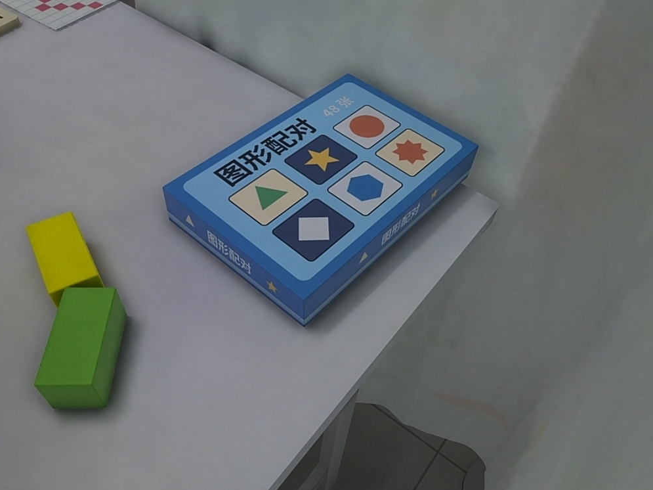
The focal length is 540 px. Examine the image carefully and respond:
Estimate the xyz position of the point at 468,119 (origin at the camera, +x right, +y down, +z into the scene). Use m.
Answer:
(0.110, -0.098, 0.424)

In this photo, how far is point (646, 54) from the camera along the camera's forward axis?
31.5cm

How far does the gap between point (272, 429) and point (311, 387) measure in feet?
0.108

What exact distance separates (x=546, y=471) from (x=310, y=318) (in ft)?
0.861

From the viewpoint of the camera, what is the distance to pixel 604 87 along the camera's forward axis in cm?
34.1

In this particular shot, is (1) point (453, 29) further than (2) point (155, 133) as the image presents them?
No

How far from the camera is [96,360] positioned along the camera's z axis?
0.285m

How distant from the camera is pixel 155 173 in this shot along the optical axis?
41.8 centimetres

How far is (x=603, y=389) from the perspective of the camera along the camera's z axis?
404mm

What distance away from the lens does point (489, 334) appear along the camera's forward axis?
58.6 cm

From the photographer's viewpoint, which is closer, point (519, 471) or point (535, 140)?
point (535, 140)

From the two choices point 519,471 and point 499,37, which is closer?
point 499,37

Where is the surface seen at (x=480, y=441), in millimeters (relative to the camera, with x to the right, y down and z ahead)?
(223, 285, 791)

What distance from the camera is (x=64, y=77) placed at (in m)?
0.487

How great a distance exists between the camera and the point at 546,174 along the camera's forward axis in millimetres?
408

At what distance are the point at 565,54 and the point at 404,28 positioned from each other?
12.8 cm

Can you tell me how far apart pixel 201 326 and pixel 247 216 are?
0.246 feet

